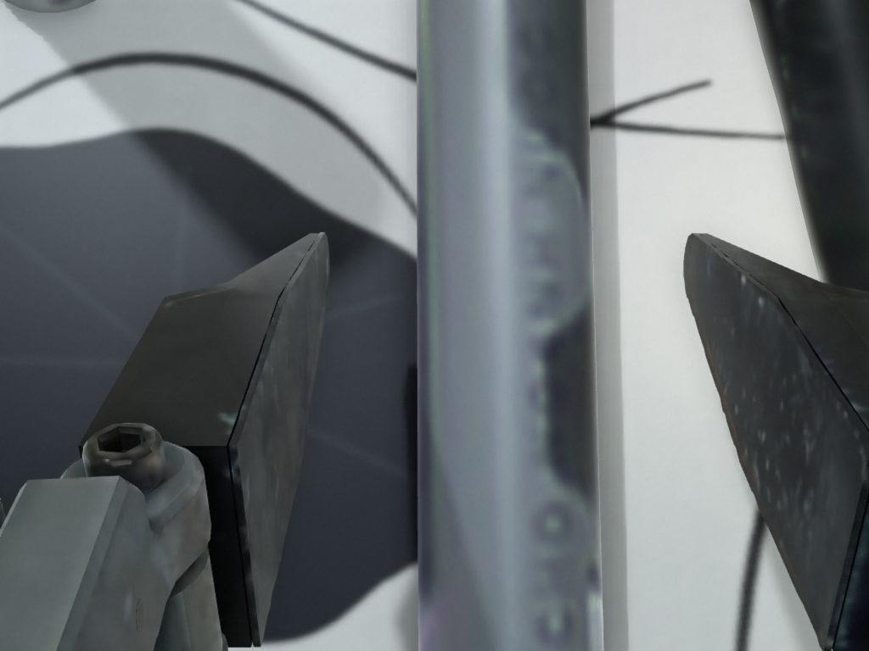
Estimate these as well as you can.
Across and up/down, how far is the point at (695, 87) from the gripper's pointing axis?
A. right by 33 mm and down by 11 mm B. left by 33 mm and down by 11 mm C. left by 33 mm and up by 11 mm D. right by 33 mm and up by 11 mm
D. right by 33 mm and up by 11 mm
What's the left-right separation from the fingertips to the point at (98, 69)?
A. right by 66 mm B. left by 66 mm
B. left by 66 mm
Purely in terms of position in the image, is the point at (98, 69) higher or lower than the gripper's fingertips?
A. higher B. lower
A. higher
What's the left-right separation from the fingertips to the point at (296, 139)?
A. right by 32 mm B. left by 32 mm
B. left by 32 mm
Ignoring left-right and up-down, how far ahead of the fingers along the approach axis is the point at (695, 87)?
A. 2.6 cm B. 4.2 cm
B. 4.2 cm
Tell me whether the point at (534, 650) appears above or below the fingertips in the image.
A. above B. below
B. below
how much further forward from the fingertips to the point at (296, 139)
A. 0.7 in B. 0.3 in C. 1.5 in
C. 1.5 in
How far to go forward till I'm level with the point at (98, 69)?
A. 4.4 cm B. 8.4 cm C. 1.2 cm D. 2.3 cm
A. 4.4 cm
